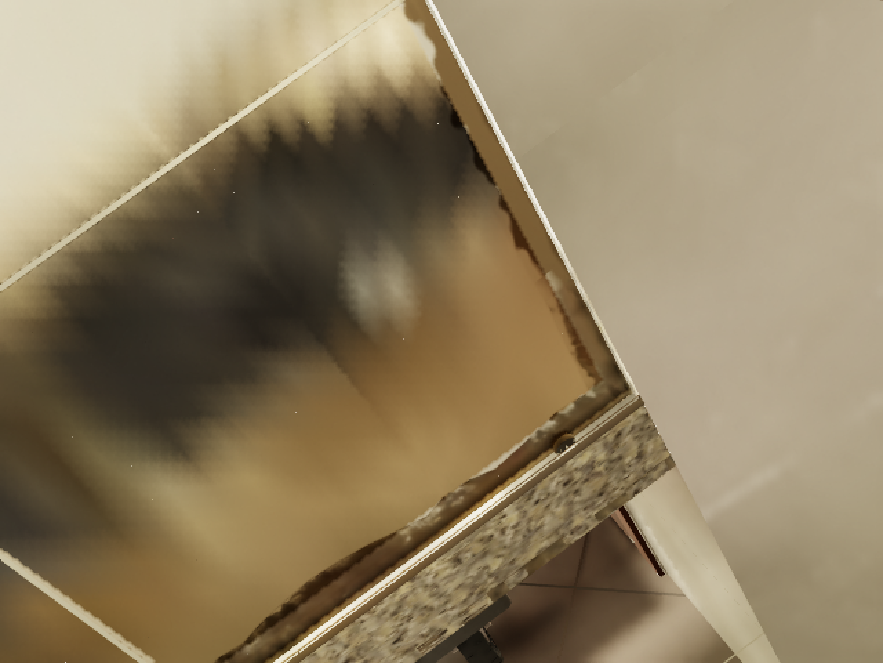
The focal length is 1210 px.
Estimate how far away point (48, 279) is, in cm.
78.0
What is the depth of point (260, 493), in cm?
96.1
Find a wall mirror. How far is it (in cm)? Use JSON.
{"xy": [315, 336], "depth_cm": 90.0}
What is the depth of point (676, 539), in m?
1.58
